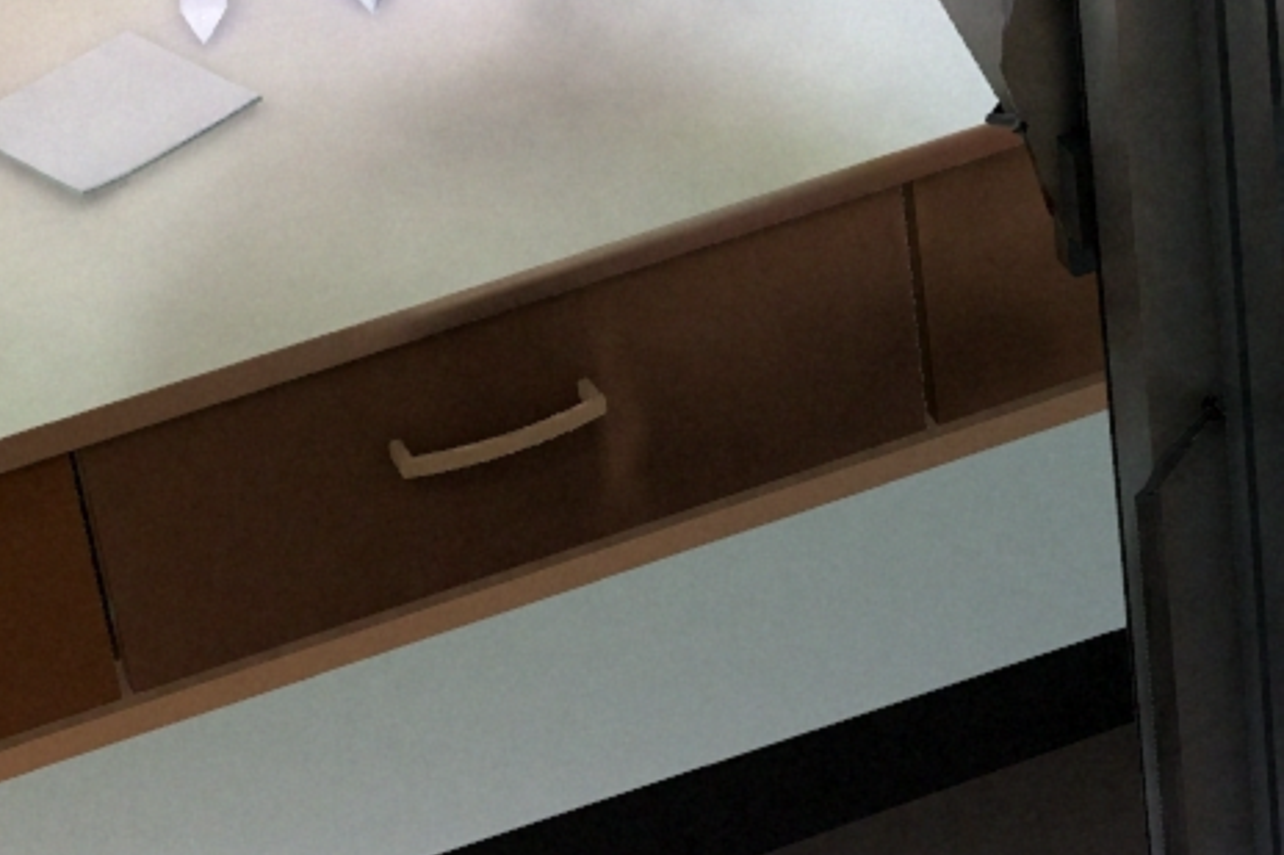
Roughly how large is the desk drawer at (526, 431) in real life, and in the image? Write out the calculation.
Actual size: about 38.5 cm
Edge pixels: (102, 573), (912, 303)
Size in pixels = sqrt((912 - 102)^2 + (573 - 303)^2) = 854 px
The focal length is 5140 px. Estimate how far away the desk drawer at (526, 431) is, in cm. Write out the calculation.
Distance = focal length * actual size / size in pixels = 5140 * 38.5 / 854 = 231.7 cm
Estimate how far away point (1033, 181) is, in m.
2.308
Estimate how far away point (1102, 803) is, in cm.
250.3
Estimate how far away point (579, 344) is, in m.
2.261
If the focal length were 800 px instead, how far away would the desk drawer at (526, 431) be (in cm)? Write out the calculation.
Distance = focal length * actual size / size in pixels = 800 * 38.5 / 854 = 36.1 cm
